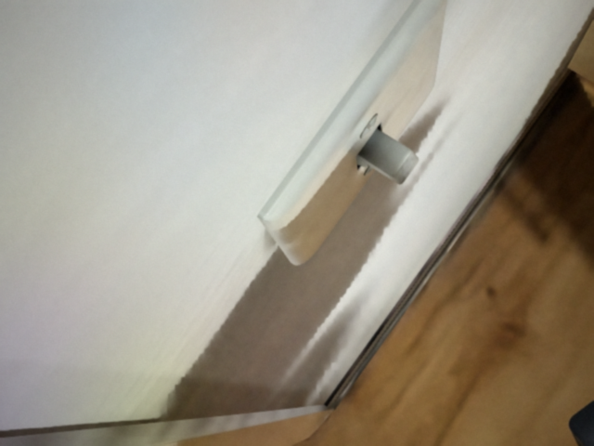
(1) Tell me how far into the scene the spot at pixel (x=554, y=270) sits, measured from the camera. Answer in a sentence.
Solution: The depth is 1.55m.
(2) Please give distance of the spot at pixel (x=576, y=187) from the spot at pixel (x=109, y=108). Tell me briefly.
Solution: Approximately 1.41m.
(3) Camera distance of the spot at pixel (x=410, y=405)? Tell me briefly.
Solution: Around 1.54m.
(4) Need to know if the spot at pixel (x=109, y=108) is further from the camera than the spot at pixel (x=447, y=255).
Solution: no
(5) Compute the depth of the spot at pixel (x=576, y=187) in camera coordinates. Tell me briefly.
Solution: Roughly 1.56m from the viewpoint.
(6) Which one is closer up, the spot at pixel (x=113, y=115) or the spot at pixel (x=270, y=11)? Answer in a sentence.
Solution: The spot at pixel (x=113, y=115) is closer to the camera.
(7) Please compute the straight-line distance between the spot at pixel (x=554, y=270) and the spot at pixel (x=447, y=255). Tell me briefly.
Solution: Just about 0.11m.
